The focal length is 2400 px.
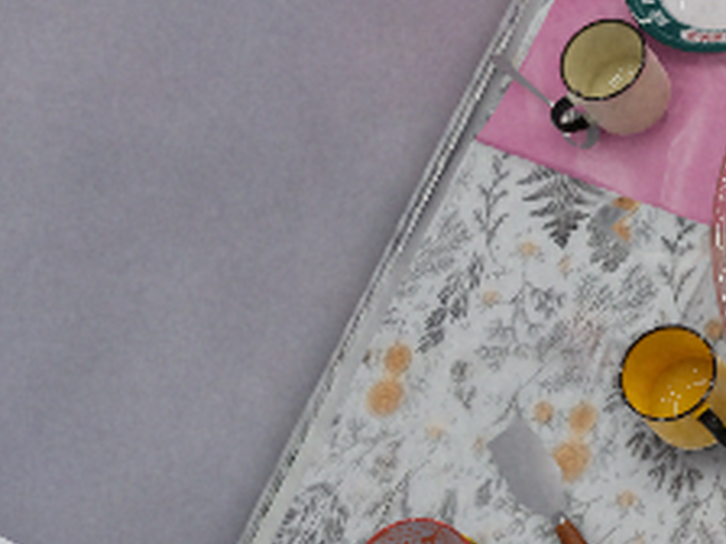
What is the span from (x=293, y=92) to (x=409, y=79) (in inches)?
7.13

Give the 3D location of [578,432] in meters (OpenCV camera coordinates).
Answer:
(0.194, 0.144, 2.166)

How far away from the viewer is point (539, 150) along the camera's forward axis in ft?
7.511

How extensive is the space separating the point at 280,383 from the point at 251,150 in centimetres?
25.8

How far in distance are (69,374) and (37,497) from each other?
108 millimetres

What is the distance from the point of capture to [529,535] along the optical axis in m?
2.147

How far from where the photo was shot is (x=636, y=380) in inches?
82.65

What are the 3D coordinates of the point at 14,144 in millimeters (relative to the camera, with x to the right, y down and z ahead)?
(-272, -100, 1879)

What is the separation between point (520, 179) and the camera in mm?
2297

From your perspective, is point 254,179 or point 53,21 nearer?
point 53,21

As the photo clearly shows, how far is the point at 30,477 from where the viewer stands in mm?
2016

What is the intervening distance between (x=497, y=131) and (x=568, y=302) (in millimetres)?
202

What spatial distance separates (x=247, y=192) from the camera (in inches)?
84.32

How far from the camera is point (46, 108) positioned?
189.7 cm

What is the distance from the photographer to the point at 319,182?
2226mm
